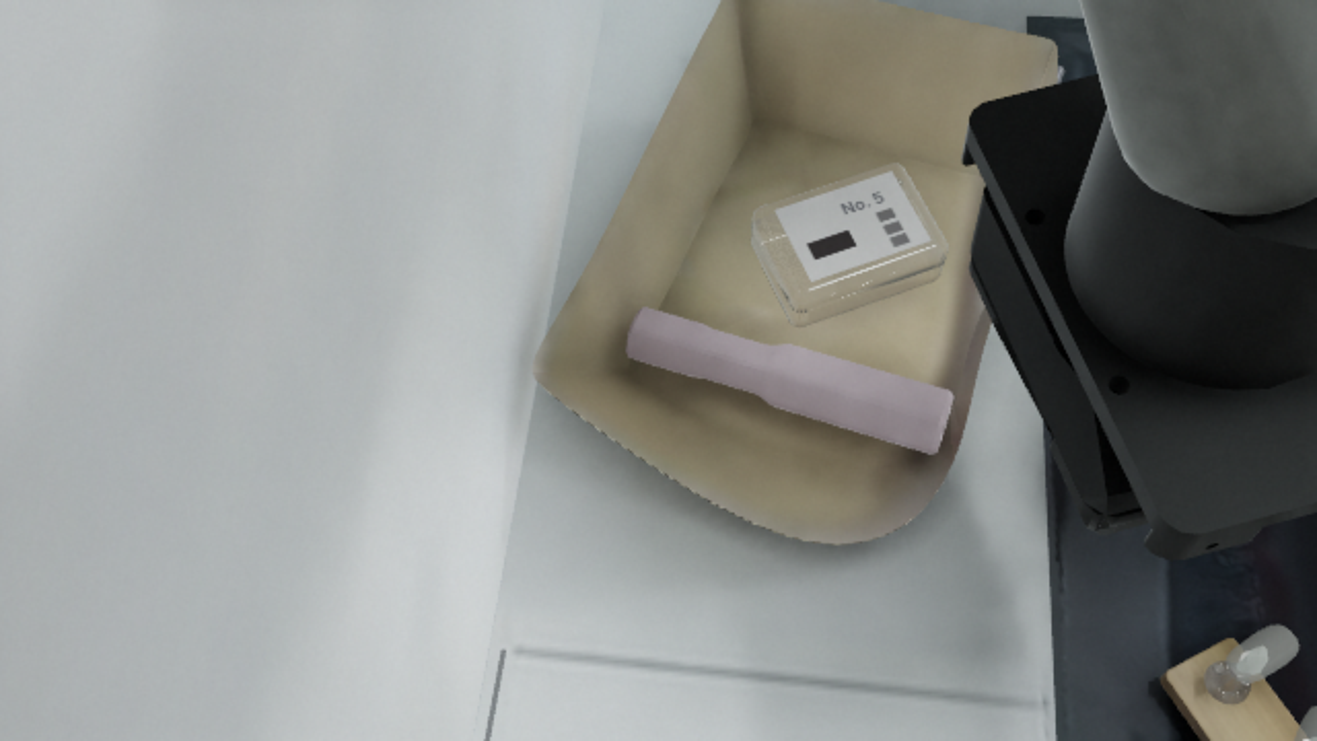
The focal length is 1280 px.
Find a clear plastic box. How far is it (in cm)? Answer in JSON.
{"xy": [801, 254], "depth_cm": 41.7}
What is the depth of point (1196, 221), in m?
0.20
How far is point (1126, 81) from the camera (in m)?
0.19
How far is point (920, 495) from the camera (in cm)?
39.3
